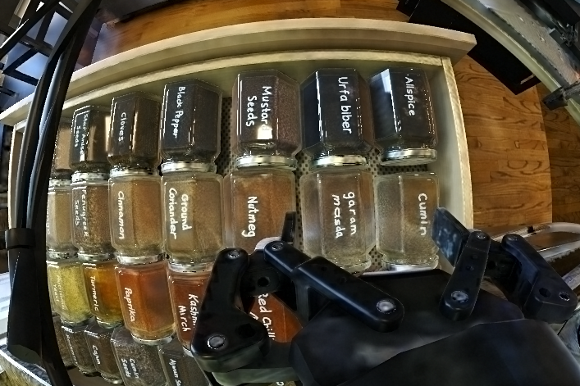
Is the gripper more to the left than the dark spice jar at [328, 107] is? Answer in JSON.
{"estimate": false}
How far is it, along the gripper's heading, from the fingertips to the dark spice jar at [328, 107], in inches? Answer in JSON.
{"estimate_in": 3.8}
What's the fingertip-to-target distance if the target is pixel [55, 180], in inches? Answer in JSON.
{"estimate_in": 15.6}
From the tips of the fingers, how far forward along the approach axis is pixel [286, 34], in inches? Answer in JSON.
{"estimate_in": 3.7}
